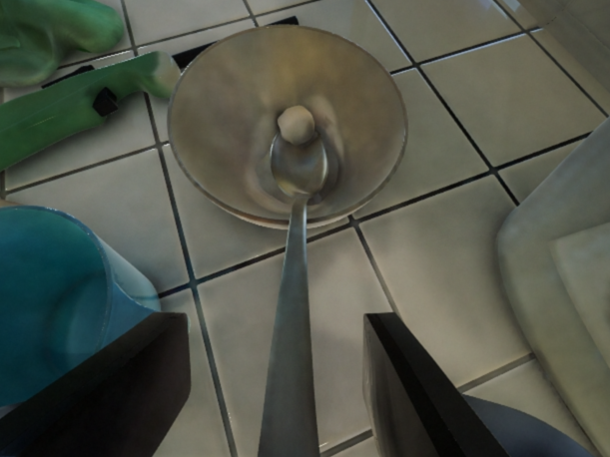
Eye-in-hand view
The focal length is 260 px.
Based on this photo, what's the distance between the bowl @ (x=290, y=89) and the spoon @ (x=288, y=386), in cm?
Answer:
Between the bowl @ (x=290, y=89) and the spoon @ (x=288, y=386), the distance is 17.8cm.
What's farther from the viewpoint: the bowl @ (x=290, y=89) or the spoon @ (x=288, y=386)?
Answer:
Of the bowl @ (x=290, y=89) and the spoon @ (x=288, y=386), the camera is farther from the bowl.
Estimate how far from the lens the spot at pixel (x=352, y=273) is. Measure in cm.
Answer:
The range from the camera to the spot at pixel (x=352, y=273) is 16.7cm.
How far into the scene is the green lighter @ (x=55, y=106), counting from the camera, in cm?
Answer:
The green lighter @ (x=55, y=106) sits 18.9cm from the camera.
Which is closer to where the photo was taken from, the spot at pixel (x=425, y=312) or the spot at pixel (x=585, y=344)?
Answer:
Of the spot at pixel (x=585, y=344) and the spot at pixel (x=425, y=312), the one nearer the lens is the spot at pixel (x=585, y=344).
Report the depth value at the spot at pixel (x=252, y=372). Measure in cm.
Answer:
The photo places the spot at pixel (x=252, y=372) at a depth of 14.9cm.
